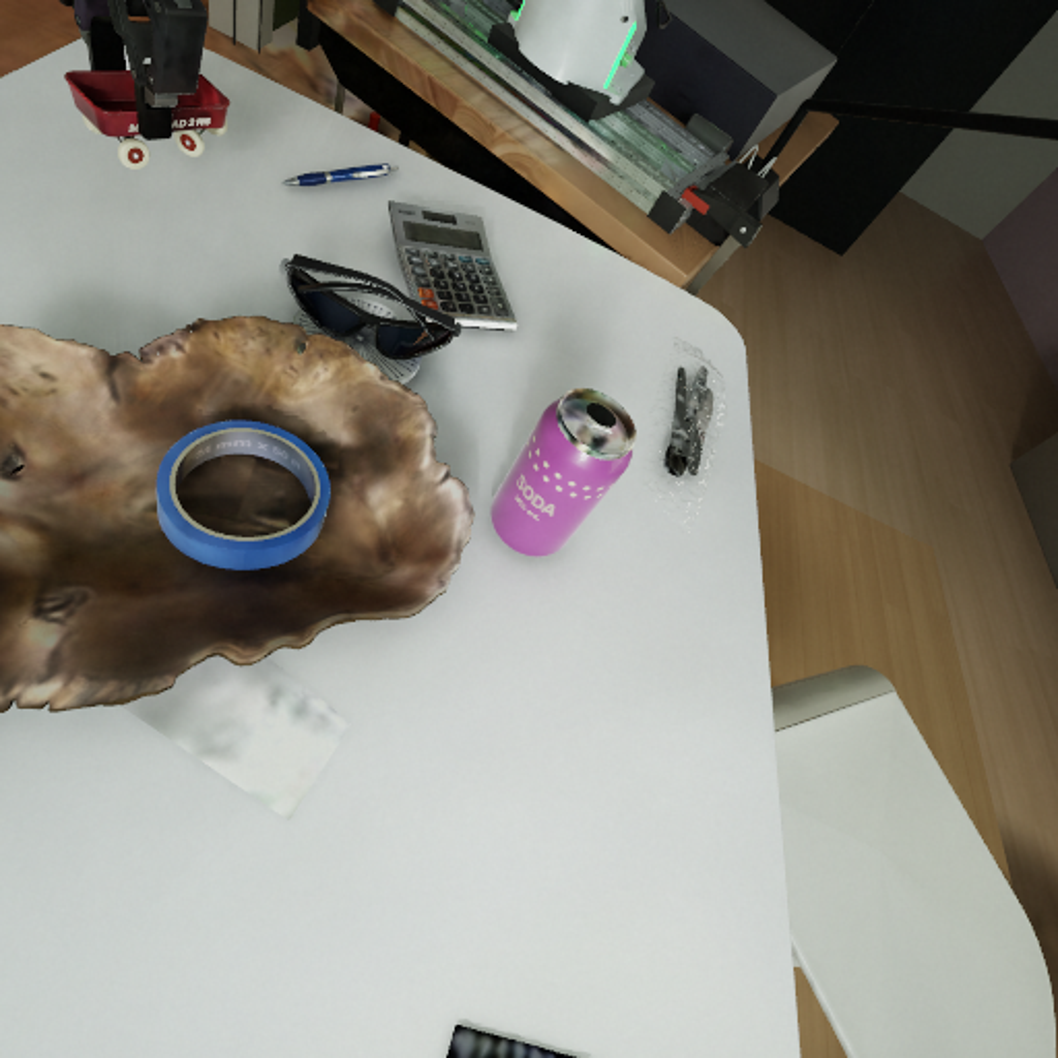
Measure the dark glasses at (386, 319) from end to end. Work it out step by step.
True size ≈ 12.8 cm
Opposite edges: (287, 280), (448, 343)
Size in the image = √((448 - 287)² + (343 - 280)²) = 173 px
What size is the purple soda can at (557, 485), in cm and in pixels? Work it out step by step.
True size ≈ 12.7 cm
Opposite edges: (518, 551), (611, 397)
Size in the image = √((611 - 518)² + (551 - 397)²) = 180 px
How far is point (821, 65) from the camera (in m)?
1.276
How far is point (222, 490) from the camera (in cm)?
39.7
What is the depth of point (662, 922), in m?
0.370
